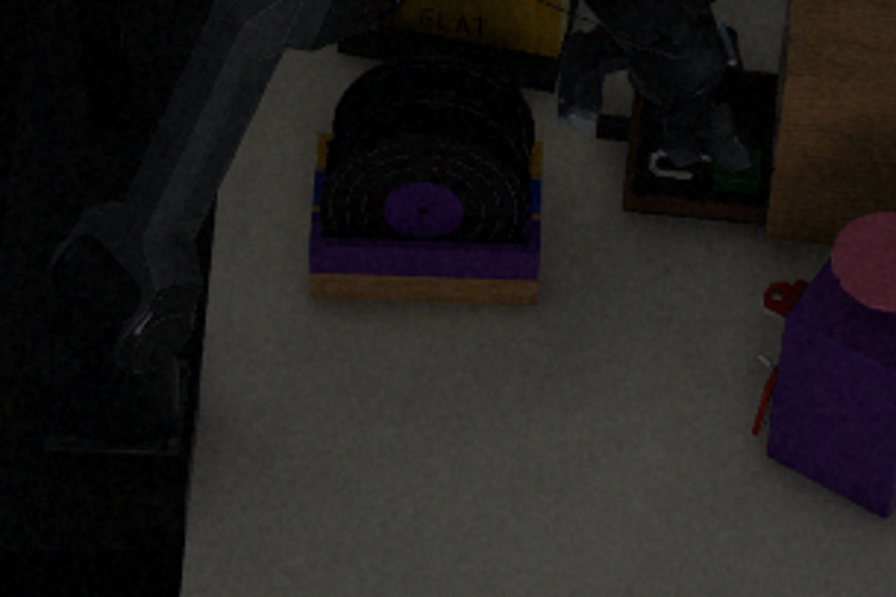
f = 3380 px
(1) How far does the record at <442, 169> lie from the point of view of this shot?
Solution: 2.43 metres
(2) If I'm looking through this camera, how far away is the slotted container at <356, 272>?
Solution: 2.48 metres
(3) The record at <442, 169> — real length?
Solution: 0.14 metres
